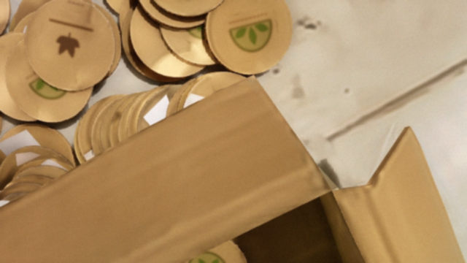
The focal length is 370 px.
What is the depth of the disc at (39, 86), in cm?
22.7
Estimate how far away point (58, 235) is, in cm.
17.4
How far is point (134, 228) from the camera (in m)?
0.160
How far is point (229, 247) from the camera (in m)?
0.252
